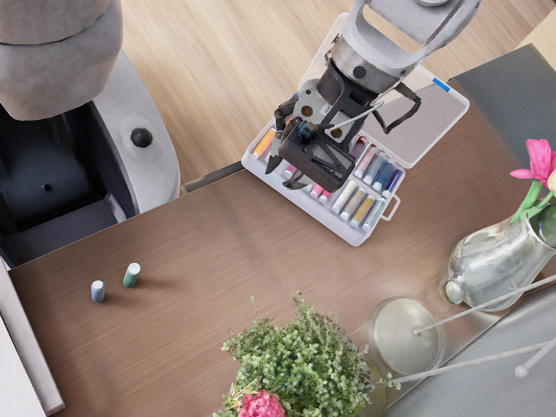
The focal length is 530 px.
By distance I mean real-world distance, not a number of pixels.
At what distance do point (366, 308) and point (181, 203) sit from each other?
31.5 cm

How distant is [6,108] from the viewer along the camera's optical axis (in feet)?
2.25

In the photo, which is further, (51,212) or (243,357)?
(51,212)

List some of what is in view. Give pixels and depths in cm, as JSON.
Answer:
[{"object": "metal stand", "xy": [524, 372], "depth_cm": 39.4}, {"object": "blue spool", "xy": [96, 296], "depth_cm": 65.4}, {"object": "green potted plant", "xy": [313, 378], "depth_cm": 55.2}, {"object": "orange-yellow spool", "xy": [261, 147], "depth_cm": 80.8}, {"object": "dark green spool", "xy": [132, 272], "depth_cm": 65.5}]

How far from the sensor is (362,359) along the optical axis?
0.60 metres

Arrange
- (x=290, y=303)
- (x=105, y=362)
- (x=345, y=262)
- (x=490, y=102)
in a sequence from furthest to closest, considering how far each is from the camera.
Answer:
(x=490, y=102) → (x=345, y=262) → (x=290, y=303) → (x=105, y=362)

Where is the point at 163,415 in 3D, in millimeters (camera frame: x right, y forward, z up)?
(-141, 657, -254)

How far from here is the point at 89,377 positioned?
0.65 metres

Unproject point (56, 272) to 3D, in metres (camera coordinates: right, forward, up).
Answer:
(-0.285, 0.688, -0.083)

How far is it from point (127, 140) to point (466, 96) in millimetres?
714

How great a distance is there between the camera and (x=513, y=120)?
1073 millimetres

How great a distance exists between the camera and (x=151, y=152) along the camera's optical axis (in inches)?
46.78

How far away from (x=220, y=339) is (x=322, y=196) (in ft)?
0.85

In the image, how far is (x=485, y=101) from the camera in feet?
3.52

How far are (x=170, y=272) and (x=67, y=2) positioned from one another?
35.7 cm

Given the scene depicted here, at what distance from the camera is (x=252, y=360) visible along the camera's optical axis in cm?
56.4

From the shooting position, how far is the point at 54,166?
120.4 centimetres

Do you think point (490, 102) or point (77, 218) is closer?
point (490, 102)
